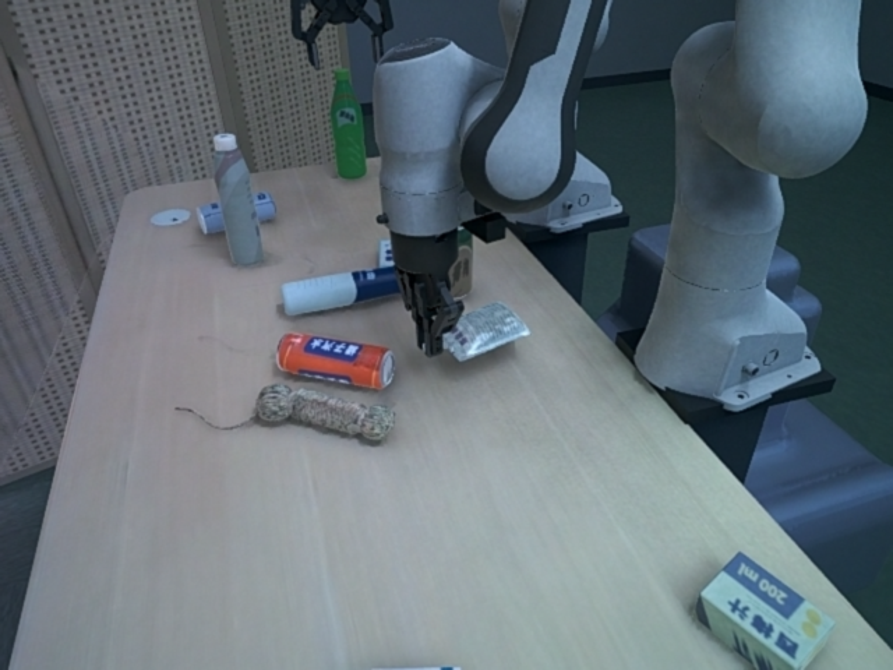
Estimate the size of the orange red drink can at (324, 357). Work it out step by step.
Real span: about 15.1 cm
Endpoints: (276, 350), (393, 369)
Span in the image = sqrt((393 - 276)^2 + (369 - 350)^2) = 119 px
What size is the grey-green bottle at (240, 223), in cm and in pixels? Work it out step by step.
Real span: about 18.9 cm
Endpoints: (226, 150), (249, 264)
Span in the image = sqrt((249 - 226)^2 + (264 - 150)^2) = 116 px
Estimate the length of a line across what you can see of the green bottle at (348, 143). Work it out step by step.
Real span: about 19.7 cm
Endpoints: (341, 81), (353, 178)
Span in the image = sqrt((353 - 341)^2 + (178 - 81)^2) = 98 px
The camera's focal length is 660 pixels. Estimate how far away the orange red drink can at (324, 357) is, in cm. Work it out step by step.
Depth = focal length * real span / span in the image = 660 * 15.1 / 119 = 83.7 cm
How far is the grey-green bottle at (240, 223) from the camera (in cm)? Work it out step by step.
Depth = focal length * real span / span in the image = 660 * 18.9 / 116 = 107.5 cm
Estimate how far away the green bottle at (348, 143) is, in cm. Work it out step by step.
Depth = focal length * real span / span in the image = 660 * 19.7 / 98 = 132.7 cm
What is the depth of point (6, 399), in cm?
155.1
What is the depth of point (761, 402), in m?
0.781
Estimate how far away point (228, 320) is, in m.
0.977
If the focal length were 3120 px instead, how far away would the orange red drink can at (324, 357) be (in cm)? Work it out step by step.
Depth = focal length * real span / span in the image = 3120 * 15.1 / 119 = 395.9 cm
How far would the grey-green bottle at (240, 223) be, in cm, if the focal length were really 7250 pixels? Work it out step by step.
Depth = focal length * real span / span in the image = 7250 * 18.9 / 116 = 1181.2 cm
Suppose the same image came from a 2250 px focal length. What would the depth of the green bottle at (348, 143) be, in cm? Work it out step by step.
Depth = focal length * real span / span in the image = 2250 * 19.7 / 98 = 452.3 cm
